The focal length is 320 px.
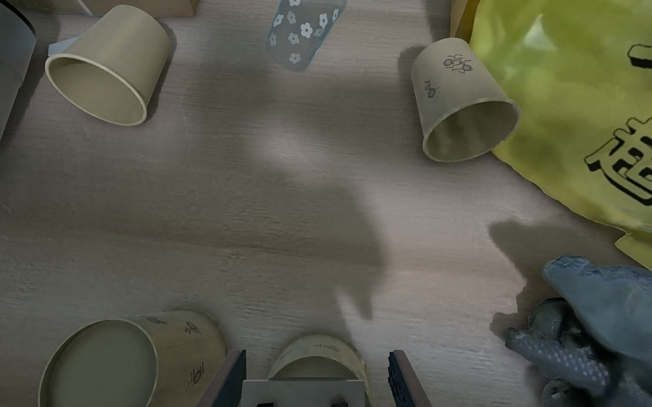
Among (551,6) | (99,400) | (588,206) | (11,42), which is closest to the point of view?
(99,400)

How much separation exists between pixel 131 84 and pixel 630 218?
387 millimetres

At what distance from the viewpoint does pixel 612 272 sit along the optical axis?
19.2 cm

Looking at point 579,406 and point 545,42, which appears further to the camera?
point 545,42

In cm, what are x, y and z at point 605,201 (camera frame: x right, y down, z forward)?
(20.7, -0.2, 23.5)

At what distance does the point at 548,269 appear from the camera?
19.9cm

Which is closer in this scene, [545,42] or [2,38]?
[545,42]

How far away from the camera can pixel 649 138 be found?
206 millimetres

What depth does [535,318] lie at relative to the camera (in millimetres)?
221

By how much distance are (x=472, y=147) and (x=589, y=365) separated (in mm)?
173

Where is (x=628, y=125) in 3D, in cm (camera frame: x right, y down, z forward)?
(20.0, -5.2, 21.0)

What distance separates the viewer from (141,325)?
0.15m

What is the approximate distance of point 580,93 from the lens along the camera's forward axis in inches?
9.00

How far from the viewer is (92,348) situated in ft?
0.50

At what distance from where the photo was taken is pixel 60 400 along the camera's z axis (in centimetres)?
14.6

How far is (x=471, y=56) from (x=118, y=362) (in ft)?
1.00

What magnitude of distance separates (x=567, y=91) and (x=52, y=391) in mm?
359
